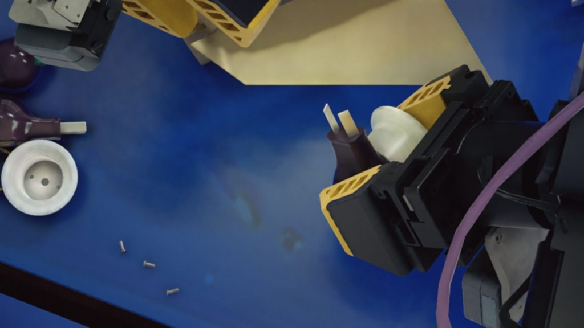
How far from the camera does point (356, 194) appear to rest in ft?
3.751

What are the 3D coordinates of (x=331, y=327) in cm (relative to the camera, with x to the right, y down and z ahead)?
(2.5, 10.5, 137.2)

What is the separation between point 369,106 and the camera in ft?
4.555

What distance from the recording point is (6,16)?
140.2cm

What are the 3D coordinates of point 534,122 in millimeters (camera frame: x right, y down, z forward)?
(128, -22, 1129)

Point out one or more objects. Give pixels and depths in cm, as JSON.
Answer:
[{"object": "white socket cup", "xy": [39, 181], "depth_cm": 138.6}]

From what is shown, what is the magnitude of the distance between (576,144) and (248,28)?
0.611 ft

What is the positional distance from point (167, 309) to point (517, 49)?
0.927ft

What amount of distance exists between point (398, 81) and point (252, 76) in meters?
0.087

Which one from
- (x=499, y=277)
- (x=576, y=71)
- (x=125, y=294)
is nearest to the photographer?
(x=576, y=71)

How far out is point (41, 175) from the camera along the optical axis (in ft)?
4.548

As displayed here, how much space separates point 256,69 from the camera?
1279mm

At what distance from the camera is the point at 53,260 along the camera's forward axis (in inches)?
54.41

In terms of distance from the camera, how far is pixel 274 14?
1289 millimetres

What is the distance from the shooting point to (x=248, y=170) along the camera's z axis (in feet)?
4.546

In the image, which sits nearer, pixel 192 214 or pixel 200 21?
pixel 200 21

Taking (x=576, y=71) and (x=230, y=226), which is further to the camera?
(x=230, y=226)

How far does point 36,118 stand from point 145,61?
0.271 feet
